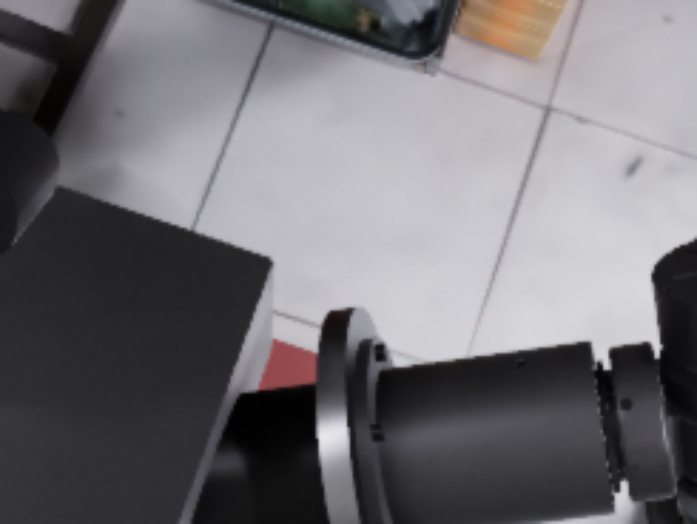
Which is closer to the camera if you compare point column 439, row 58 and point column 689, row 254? It looks like point column 689, row 254 is nearer.
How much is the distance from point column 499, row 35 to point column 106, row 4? Looks like 0.54 m.
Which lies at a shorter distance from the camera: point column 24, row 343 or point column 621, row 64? Point column 24, row 343 is the nearer one.
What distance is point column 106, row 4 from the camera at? It's 1.91 m away.
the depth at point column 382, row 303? I'd say 1.88 m.
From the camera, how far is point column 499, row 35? Roughly 1.94 m.
